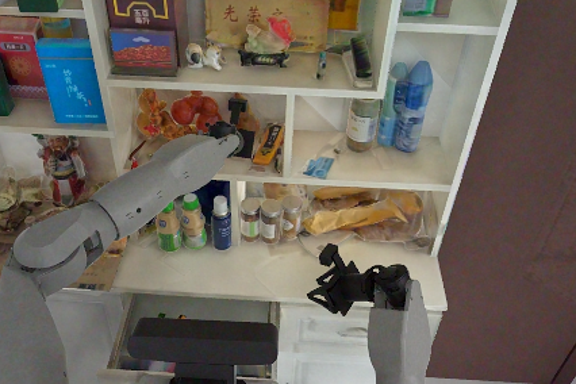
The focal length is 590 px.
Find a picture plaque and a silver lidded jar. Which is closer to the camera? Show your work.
Picture plaque: at (160, 57), depth ~ 127.9 cm
Silver lidded jar: at (248, 221), depth ~ 156.6 cm
Comparison: 127.9 < 156.6
Answer: picture plaque
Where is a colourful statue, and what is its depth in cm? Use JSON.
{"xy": [65, 192], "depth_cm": 166.2}
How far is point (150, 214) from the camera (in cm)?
113.2
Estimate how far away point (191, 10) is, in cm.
137.6
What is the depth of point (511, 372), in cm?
231.9
